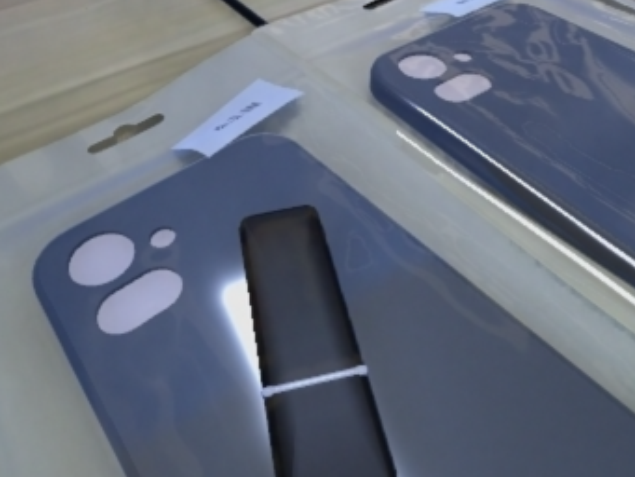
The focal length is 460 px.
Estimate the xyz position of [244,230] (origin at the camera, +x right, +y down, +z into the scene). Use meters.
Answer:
(-0.016, -0.002, 0.097)

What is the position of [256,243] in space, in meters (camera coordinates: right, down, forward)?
(-0.013, 0.001, 0.095)

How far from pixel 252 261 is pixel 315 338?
0.02m

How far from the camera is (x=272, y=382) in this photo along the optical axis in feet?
0.25

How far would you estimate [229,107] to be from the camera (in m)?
0.14

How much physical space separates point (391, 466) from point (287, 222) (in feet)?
0.17

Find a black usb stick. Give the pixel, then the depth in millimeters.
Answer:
(315,455), 69 millimeters

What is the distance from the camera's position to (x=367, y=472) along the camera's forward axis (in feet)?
0.22

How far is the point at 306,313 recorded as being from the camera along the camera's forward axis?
0.276 feet

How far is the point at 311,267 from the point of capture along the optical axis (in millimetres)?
90

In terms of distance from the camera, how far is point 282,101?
0.14m

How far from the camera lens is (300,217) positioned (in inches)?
3.88

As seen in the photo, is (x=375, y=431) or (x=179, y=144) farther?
(x=179, y=144)

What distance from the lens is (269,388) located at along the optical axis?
0.08 m

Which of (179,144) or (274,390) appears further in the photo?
(179,144)

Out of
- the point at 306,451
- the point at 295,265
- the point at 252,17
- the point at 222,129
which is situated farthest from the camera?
the point at 252,17
